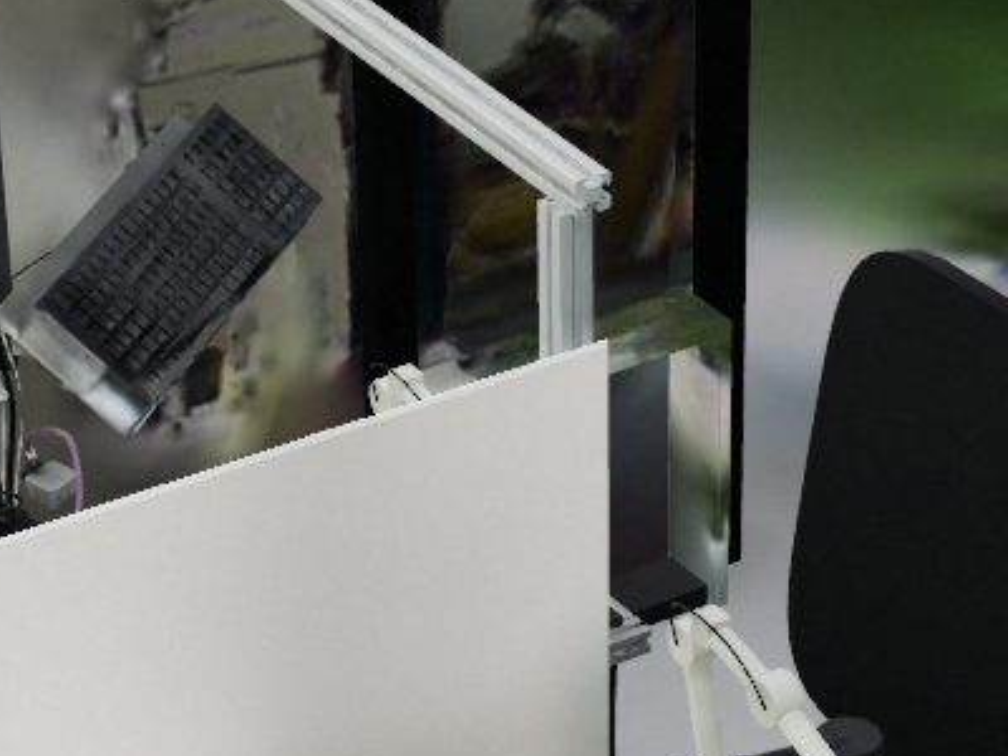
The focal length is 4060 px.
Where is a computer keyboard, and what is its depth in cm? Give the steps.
Position in the image: (212, 225)
Endpoints: (123, 203), (236, 303)
Apparent span = sqrt((236 - 123)^2 + (303 - 203)^2) = 151 px
True span: about 15.7 cm
Depth = focal length * true span / apparent span = 4060 * 15.7 / 151 = 422.1 cm
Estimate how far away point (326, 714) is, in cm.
301.6
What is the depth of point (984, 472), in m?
4.113
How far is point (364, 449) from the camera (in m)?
2.926
